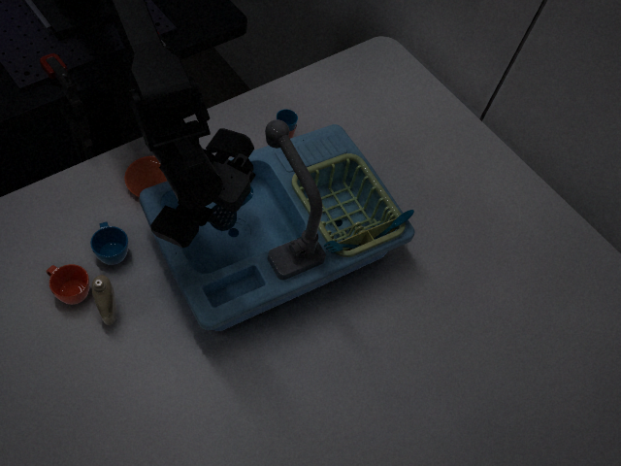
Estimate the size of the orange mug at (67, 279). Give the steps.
True span ≈ 6.3 cm
Opposite edges: (65, 265), (73, 303)
Apparent span = sqrt((73 - 65)^2 + (303 - 265)^2) = 39 px
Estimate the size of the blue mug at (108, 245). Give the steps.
True span ≈ 6.1 cm
Opposite edges: (101, 261), (118, 227)
Apparent span = sqrt((118 - 101)^2 + (261 - 227)^2) = 38 px
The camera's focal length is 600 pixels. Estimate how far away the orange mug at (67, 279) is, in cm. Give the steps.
Distance from the camera = focal length * true span / apparent span = 600 * 6.3 / 39 = 96.9 cm
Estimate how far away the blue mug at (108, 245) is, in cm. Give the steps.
Distance from the camera = focal length * true span / apparent span = 600 * 6.1 / 38 = 96.3 cm
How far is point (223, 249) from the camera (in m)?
1.005
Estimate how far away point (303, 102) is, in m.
1.256
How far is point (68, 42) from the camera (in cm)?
108.4
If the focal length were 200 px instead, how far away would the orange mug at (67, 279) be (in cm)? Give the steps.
Distance from the camera = focal length * true span / apparent span = 200 * 6.3 / 39 = 32.3 cm
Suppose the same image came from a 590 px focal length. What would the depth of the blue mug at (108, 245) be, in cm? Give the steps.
Distance from the camera = focal length * true span / apparent span = 590 * 6.1 / 38 = 94.7 cm
